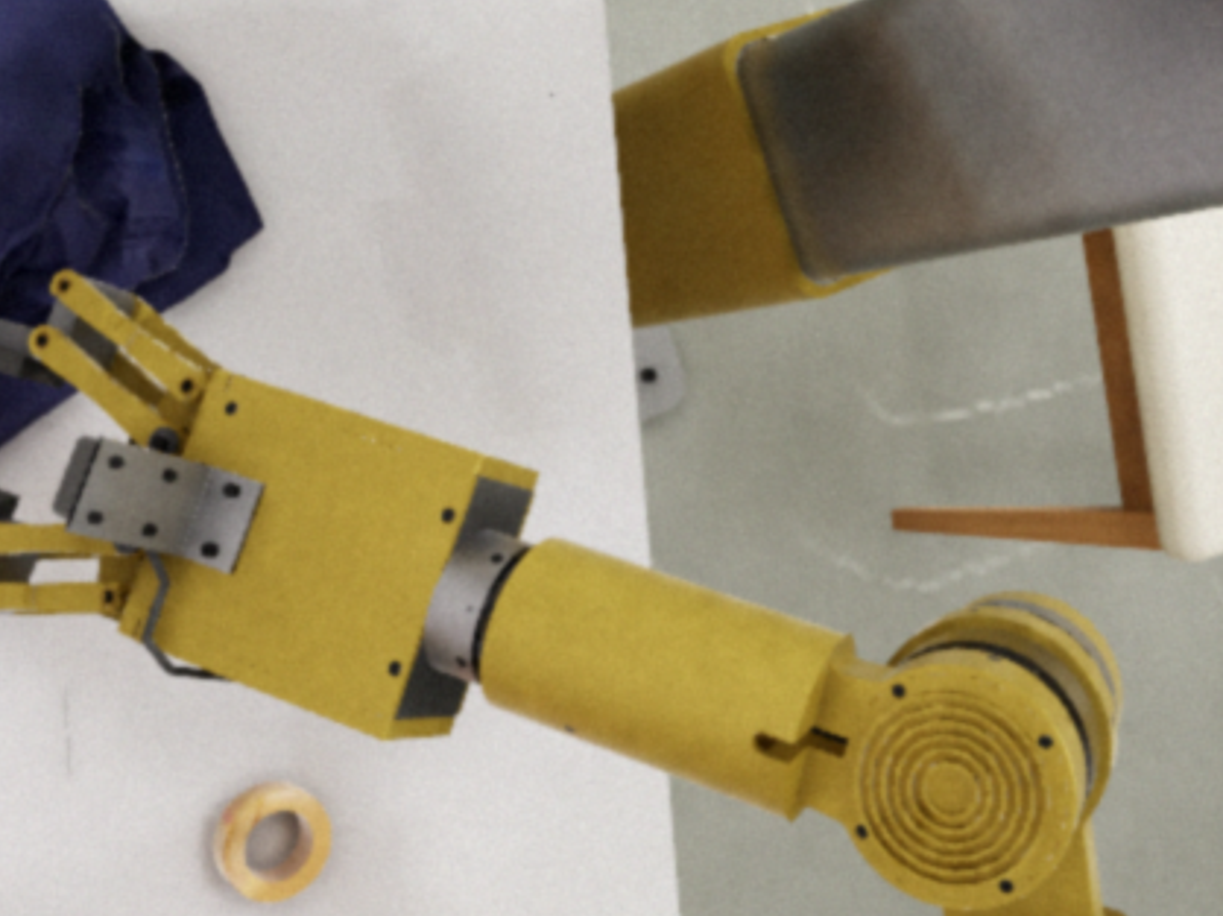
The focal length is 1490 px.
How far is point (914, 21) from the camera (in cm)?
72.6
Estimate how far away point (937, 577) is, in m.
1.858
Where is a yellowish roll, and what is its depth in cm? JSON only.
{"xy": [285, 794], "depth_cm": 61.3}
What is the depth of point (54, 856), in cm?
58.3
